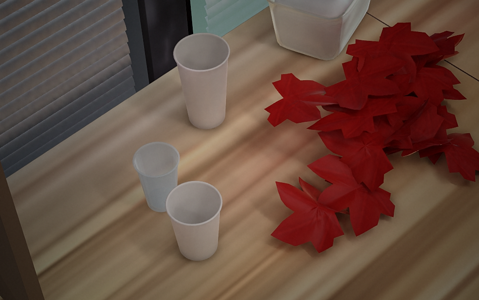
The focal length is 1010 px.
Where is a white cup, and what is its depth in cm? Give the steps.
Pixel: (198, 66)
Endpoints: (196, 33), (219, 124)
Size in pixels = sqrt((219 - 196)**2 + (124 - 33)**2) = 94 px
Actual size ~ 13.6 cm
Depth = focal length * actual size / size in pixels = 1010 * 13.6 / 94 = 146.1 cm
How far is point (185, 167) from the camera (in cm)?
138.3
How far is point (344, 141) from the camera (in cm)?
132.3
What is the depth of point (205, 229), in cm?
122.3
